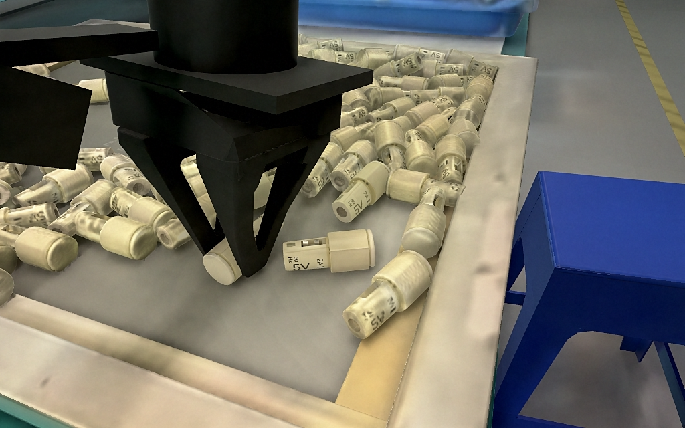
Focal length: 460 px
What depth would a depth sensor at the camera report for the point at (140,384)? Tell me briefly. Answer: Around 16.9 cm.
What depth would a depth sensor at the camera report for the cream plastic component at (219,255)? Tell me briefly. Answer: Around 22.0 cm.
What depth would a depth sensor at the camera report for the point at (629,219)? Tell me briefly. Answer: Around 65.6 cm.
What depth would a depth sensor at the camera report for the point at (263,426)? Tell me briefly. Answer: Around 15.5 cm.
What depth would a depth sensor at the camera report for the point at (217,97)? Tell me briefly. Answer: Around 15.7 cm.
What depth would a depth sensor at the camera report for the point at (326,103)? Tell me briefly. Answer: Around 19.2 cm.
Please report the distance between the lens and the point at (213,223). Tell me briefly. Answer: It's roughly 25.8 cm from the lens.
